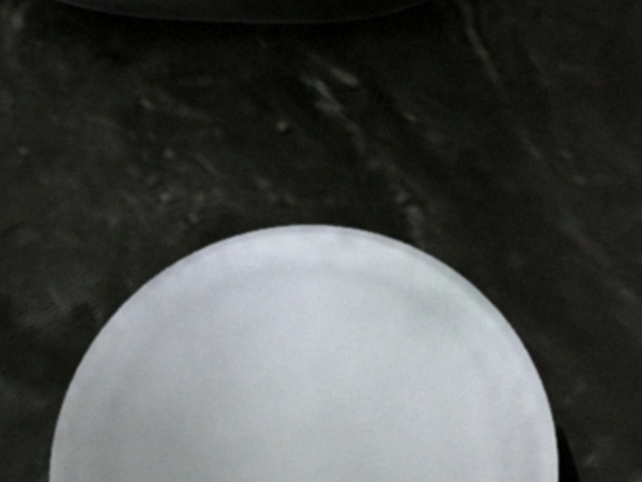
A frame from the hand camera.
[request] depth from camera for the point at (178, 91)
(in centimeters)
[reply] 24.4cm
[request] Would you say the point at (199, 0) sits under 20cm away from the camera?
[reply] no
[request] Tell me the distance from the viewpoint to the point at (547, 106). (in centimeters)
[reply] 23.9cm
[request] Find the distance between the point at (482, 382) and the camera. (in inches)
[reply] 4.2in
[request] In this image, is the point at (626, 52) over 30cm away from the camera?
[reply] no
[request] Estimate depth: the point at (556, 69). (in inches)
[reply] 9.6in
